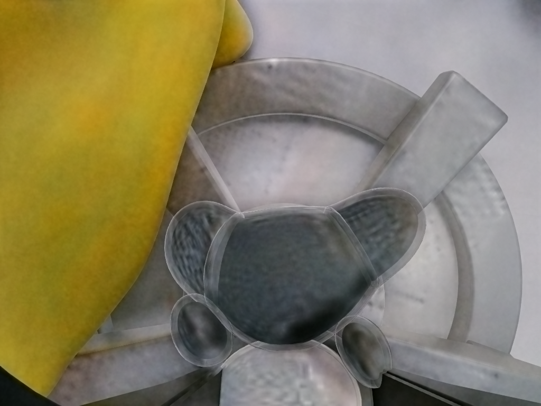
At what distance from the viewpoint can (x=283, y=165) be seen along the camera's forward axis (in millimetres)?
131

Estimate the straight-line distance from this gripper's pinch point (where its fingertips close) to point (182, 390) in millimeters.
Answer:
51

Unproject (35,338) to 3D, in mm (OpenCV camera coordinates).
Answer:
(-47, 27, 97)

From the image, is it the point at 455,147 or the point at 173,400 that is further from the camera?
the point at 455,147

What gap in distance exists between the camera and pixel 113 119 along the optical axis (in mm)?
87

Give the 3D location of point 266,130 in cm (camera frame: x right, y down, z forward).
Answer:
(-0.1, -2.0, 13.0)

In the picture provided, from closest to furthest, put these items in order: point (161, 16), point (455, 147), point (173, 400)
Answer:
point (173, 400)
point (161, 16)
point (455, 147)

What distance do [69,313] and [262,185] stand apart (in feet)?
0.193

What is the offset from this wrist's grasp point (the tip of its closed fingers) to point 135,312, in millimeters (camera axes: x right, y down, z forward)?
(-44, -10, 25)

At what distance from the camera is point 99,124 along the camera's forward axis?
0.087m

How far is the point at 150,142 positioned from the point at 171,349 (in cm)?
5.6

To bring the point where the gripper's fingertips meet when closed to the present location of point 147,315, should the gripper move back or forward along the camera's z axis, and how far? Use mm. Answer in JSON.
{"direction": "forward", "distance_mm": 25}

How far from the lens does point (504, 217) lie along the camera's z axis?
126 mm

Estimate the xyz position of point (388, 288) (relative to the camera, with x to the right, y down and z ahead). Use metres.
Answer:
(0.034, 0.024, 0.137)

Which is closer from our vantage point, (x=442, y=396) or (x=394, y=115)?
(x=442, y=396)

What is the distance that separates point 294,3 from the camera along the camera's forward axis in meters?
0.125

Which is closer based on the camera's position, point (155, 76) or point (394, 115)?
point (155, 76)

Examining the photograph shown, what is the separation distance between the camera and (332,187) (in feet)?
0.433

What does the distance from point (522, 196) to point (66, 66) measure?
0.395ft

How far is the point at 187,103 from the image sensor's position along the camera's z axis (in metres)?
0.090

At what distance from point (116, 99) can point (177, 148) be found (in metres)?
0.014

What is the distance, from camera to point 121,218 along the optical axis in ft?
0.297

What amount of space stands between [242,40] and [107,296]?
6.6cm

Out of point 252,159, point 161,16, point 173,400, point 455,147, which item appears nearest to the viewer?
point 173,400

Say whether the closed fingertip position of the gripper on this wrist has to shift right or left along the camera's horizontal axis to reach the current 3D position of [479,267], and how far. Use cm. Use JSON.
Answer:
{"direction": "right", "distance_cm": 5.2}

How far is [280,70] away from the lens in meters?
0.118

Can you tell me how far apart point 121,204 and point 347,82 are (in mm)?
63
